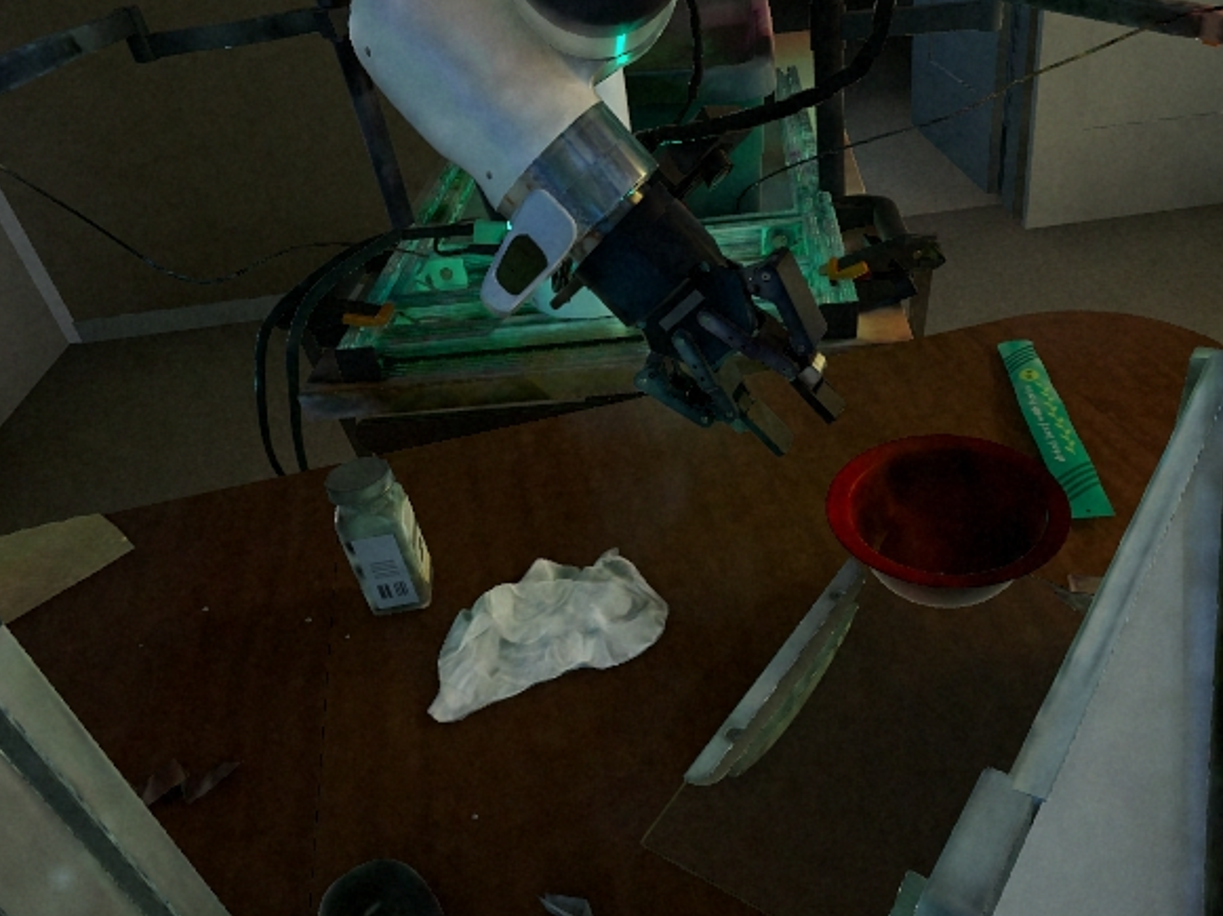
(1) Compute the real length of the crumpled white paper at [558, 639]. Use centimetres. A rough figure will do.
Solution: 15 centimeters
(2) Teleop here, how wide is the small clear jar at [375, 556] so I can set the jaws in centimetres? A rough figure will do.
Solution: 5 centimeters
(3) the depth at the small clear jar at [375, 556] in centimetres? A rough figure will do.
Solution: 67 centimeters
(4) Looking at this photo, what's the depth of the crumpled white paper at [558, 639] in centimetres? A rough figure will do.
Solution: 65 centimeters
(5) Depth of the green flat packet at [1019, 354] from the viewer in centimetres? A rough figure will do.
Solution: 87 centimeters
